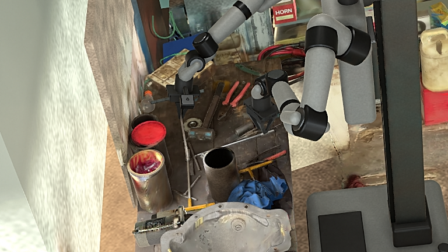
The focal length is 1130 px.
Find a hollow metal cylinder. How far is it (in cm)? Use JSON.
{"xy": [214, 162], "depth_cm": 334.7}
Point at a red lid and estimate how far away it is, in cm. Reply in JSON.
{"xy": [147, 132], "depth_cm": 337.1}
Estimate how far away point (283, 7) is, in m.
4.153
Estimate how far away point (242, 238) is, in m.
3.149
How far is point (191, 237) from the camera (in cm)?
313.5
